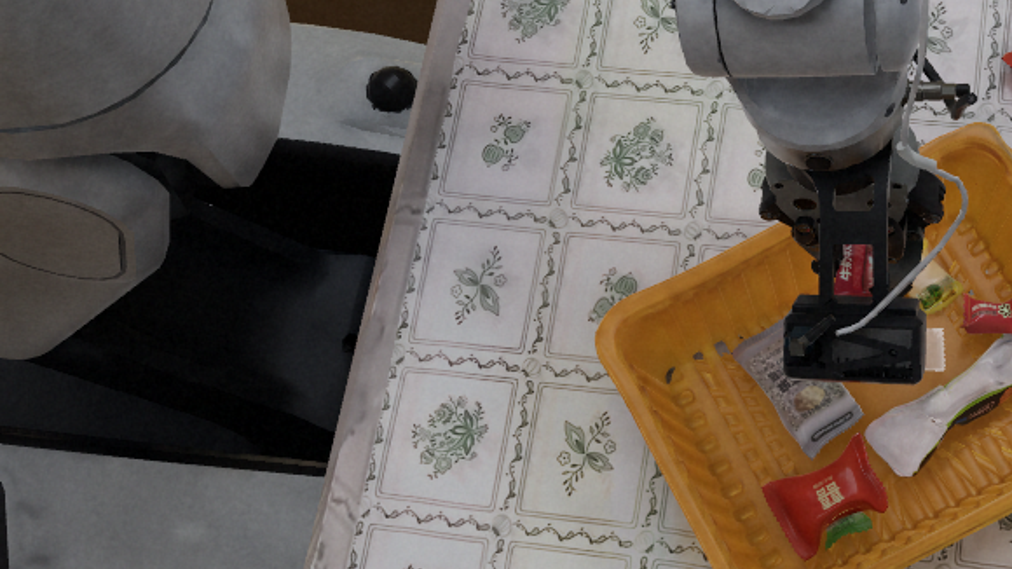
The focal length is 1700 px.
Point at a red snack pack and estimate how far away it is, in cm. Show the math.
Pixel: (786, 498)
Endpoints: (779, 525), (874, 473)
Apparent size = √((874 - 779)² + (525 - 473)²) = 108 px
Real size ≈ 6.3 cm
Depth = focal length × real size / apparent size = 1700 × 6.3 / 108 = 99.2 cm
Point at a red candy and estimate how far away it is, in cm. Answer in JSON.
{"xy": [993, 320], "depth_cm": 101.1}
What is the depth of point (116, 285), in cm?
120.0
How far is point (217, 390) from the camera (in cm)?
151.9
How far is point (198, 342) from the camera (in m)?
1.534
